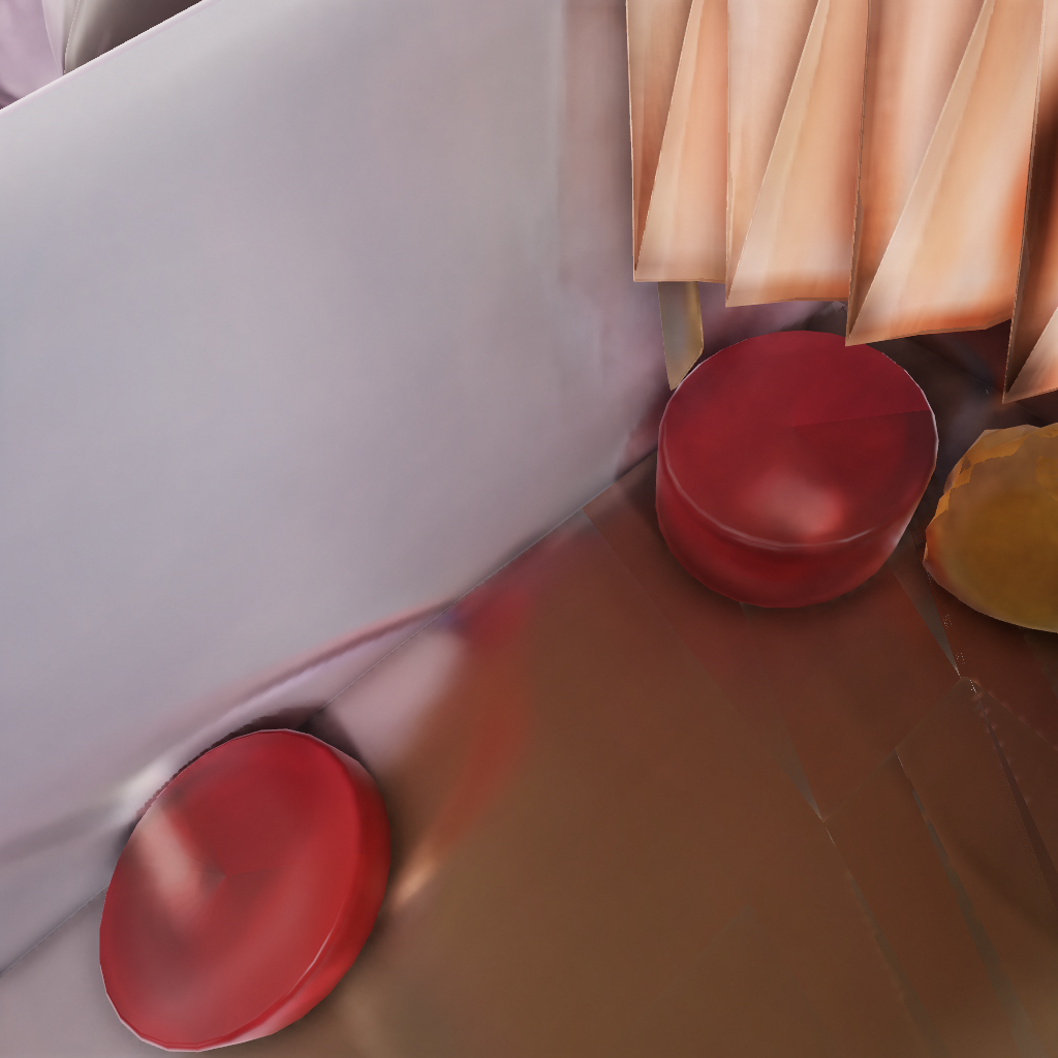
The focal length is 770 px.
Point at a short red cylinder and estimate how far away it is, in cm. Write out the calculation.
Pixel: (288, 914)
Edges: (131, 834), (355, 959)
Size in the image = √((355 − 131)² + (959 − 834)²) = 257 px
Real size ≈ 3.5 cm
Depth = focal length × real size ÷ size in the image = 770 × 3.5 ÷ 257 = 10.5 cm
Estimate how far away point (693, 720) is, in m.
0.113
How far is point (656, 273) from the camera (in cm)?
7.5
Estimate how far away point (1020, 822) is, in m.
0.099
